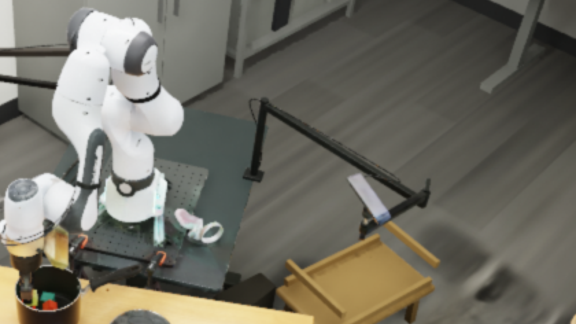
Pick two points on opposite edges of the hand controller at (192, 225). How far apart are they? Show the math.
True span ≈ 13.5 cm
Edge pixels: (177, 219), (220, 236)
Span in the image = √((220 - 177)² + (236 - 219)²) = 46 px
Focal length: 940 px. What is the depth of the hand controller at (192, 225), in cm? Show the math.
Depth = focal length · true span / span in the image = 940 · 13.5 / 46 = 275.9 cm
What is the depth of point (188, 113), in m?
3.176
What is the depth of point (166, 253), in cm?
263.7
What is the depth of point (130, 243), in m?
2.646
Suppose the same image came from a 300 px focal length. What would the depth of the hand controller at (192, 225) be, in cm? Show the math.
Depth = focal length · true span / span in the image = 300 · 13.5 / 46 = 88.0 cm
